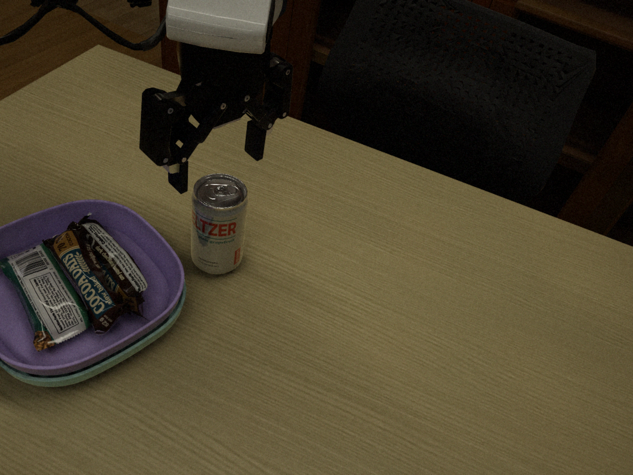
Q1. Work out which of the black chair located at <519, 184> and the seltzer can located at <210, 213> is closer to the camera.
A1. seltzer can

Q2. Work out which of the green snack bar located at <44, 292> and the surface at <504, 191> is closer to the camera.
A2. green snack bar located at <44, 292>

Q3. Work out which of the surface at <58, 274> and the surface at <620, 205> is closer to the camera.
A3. surface at <58, 274>

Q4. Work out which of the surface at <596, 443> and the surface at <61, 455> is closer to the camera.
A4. surface at <61, 455>

